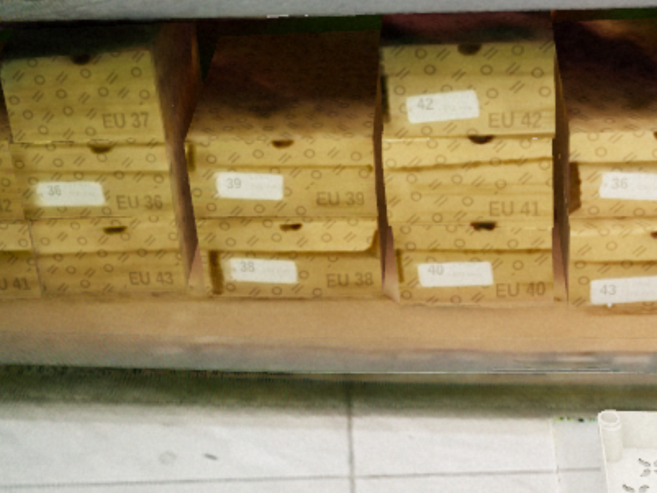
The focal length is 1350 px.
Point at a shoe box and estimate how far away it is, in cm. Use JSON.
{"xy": [474, 267], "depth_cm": 133.7}
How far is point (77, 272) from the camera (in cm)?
145.5
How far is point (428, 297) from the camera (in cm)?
136.4
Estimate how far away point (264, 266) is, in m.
1.397
